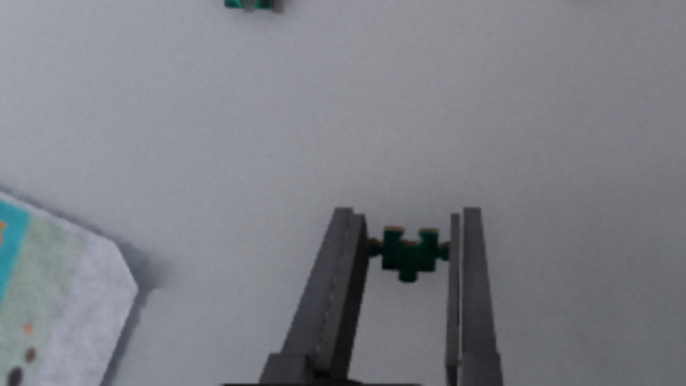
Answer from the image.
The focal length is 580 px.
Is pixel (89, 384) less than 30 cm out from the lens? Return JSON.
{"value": true}

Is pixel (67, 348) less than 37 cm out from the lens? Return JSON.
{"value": true}

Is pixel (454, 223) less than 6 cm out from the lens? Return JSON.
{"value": false}

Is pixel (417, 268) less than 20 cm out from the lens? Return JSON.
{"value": true}

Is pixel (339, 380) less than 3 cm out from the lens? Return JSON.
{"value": false}

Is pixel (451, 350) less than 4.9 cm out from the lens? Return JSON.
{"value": false}

